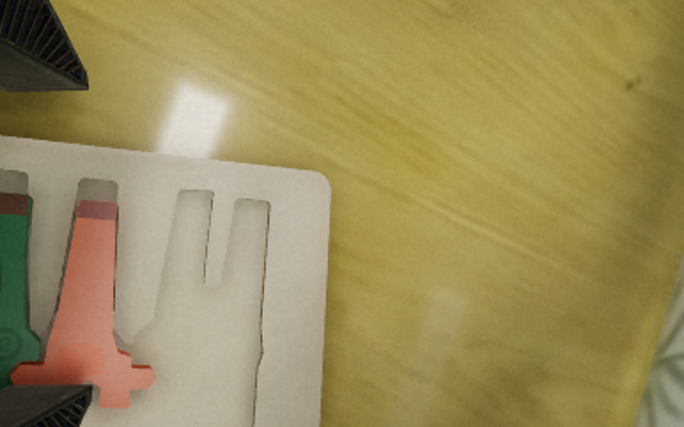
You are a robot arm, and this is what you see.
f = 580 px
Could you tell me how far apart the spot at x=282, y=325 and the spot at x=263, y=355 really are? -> 1.4cm
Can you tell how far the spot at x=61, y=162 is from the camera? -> 19.6cm
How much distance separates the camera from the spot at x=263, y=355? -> 22.2cm
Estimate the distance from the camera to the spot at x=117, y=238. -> 20.3cm
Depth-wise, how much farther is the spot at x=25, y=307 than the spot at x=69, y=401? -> 3.5cm
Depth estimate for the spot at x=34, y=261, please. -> 19.1cm
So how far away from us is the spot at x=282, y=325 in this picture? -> 22.6cm
